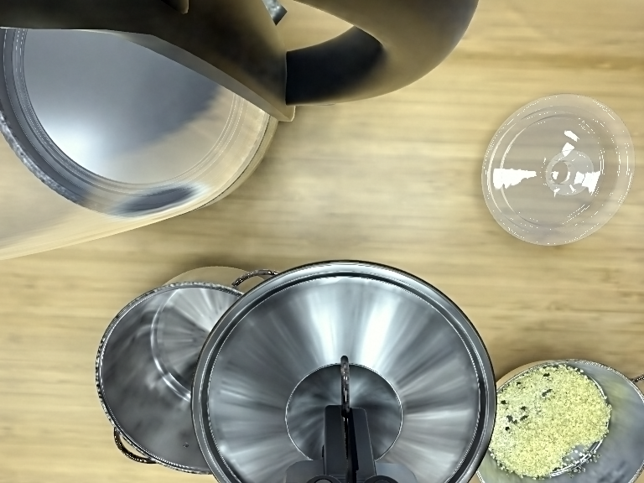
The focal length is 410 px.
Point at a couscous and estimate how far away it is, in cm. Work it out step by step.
Location: (560, 387)
Edge pixels: (523, 389), (572, 382)
Size in the image = √((572 - 523)² + (389 - 382)²) = 49 px
True size ≈ 3.4 cm
Distance = focal length · true size / size in the image = 410 · 3.4 / 49 = 28.4 cm
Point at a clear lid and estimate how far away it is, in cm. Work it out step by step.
Location: (579, 169)
Edge pixels: (482, 169), (634, 169)
Size in the image = 634 - 482 = 152 px
True size ≈ 9.1 cm
Distance = focal length · true size / size in the image = 410 · 9.1 / 152 = 24.5 cm
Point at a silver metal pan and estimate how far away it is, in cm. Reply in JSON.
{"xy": [616, 447], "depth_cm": 28.7}
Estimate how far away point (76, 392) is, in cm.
29.7
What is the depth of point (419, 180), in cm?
26.3
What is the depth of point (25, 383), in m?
0.296
